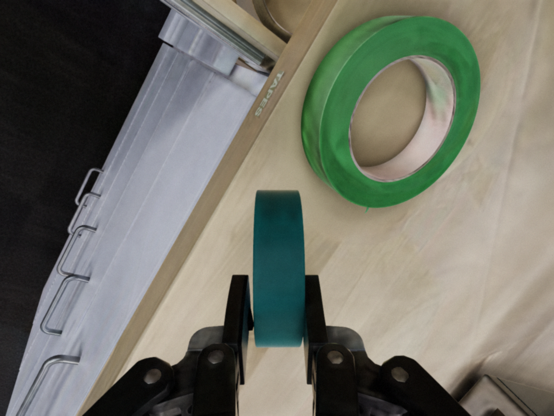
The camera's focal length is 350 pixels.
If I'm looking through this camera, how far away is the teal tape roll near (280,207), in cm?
14.5 cm
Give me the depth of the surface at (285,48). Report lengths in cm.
23.1 cm
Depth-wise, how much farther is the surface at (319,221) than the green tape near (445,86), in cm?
3.7 cm
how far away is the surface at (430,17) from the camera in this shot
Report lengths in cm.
19.3 cm
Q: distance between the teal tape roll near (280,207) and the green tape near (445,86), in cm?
15.5 cm
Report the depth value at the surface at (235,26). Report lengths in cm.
25.5 cm
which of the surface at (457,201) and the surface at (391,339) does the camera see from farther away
the surface at (391,339)
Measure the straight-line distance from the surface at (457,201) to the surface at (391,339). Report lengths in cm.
16.0 cm
